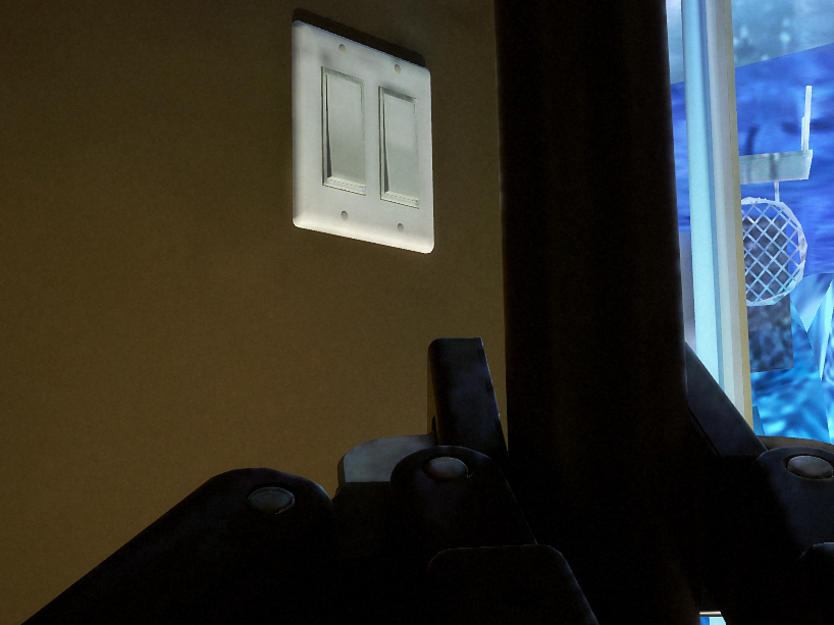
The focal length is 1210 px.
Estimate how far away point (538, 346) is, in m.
0.134
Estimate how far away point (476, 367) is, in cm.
15.5
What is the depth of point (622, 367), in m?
0.131
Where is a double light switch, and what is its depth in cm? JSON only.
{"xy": [324, 194], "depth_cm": 66.1}
